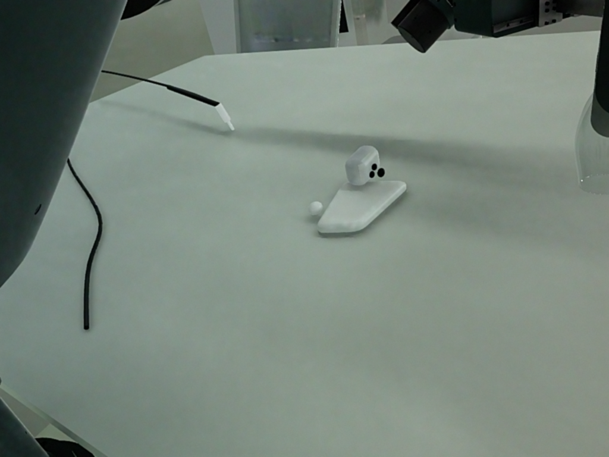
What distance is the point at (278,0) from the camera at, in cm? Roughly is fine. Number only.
193
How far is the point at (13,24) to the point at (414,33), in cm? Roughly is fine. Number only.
59
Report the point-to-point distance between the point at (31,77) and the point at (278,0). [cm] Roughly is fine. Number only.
190
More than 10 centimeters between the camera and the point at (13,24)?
Yes.
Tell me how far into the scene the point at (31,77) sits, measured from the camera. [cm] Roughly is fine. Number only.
21
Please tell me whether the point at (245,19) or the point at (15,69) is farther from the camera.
point at (245,19)
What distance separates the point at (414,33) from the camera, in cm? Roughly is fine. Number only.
67
